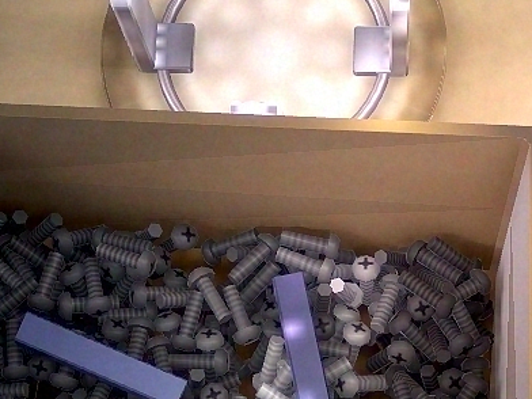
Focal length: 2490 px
### How long is the rectangular bar at pixel (130, 382) please?
about 0.051 m

